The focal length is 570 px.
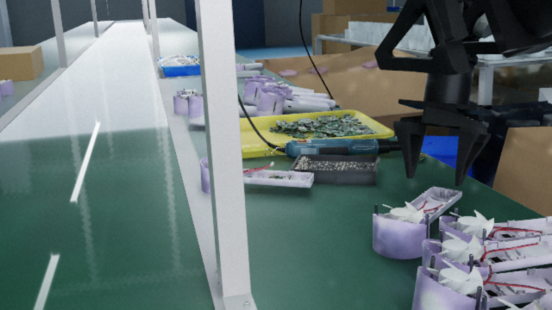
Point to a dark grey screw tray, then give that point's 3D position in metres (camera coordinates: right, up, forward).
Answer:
(335, 174), at (0.093, -0.030, 0.880)

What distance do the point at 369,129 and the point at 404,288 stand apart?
0.606m

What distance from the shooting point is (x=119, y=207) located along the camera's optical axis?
839 mm

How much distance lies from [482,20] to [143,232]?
20.01 inches

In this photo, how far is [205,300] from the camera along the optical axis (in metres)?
0.570

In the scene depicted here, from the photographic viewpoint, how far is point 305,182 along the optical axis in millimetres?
828

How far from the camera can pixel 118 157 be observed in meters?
1.110

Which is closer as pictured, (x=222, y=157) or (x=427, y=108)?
(x=222, y=157)

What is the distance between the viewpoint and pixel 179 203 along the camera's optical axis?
842 millimetres

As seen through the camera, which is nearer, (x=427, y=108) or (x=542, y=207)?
(x=427, y=108)

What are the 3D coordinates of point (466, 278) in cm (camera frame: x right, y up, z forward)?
(16.3, -10.6, 48.6)

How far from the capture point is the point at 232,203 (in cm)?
53.9

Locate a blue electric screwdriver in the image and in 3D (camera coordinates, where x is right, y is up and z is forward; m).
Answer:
(292, 146), at (0.030, 0.014, 1.004)

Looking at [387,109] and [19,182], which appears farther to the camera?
[387,109]

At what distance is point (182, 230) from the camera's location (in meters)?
0.745

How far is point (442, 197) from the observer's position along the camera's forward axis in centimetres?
76.0

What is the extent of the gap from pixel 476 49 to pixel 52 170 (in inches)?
32.10

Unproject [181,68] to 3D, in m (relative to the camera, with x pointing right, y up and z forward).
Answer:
(-0.363, 0.333, 2.182)

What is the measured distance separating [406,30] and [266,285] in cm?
30.5
